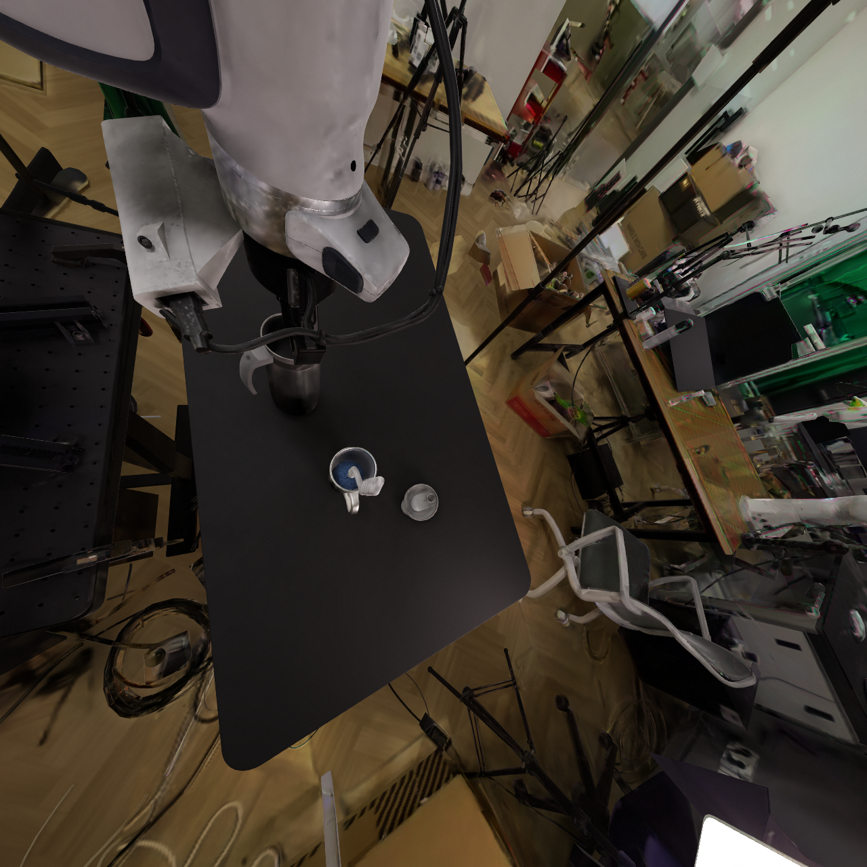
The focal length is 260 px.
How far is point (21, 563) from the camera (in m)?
0.335
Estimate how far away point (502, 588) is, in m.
0.677
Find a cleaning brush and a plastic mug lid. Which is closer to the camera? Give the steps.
Cleaning brush: at (349, 479), depth ≈ 50.0 cm
Plastic mug lid: at (424, 500), depth ≈ 64.1 cm
Compare the depths: 50.0 < 64.1
Answer: cleaning brush
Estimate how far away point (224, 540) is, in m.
0.469
